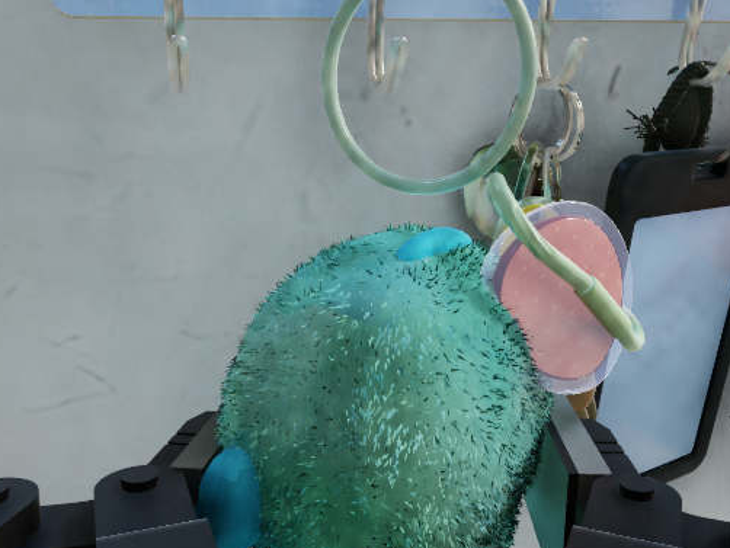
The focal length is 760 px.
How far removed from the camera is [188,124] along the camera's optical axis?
17.7 centimetres

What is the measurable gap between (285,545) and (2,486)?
0.040 metres

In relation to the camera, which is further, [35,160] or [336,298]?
[35,160]

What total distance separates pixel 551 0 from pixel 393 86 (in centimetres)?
4.9

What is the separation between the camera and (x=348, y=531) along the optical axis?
10.8 centimetres

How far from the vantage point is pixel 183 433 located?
137 mm

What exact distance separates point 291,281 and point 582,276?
0.149 ft

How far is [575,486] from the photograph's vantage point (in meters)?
0.114

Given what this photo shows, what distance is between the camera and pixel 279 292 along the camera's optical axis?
0.120 meters

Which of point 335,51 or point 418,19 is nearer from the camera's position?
point 335,51

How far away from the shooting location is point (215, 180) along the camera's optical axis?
0.184 m

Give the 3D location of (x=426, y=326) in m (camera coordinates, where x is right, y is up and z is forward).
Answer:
(0.009, -0.007, 0.107)

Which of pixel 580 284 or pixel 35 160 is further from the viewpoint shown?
pixel 35 160

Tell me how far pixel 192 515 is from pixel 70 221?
0.332ft

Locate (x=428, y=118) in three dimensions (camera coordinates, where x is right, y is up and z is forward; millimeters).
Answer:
(16, 39, 191)

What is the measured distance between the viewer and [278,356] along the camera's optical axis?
0.112 metres

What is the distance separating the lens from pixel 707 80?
0.188m

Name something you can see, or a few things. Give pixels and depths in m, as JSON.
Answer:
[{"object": "teal plush keychain", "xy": [448, 413], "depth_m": 0.107}]
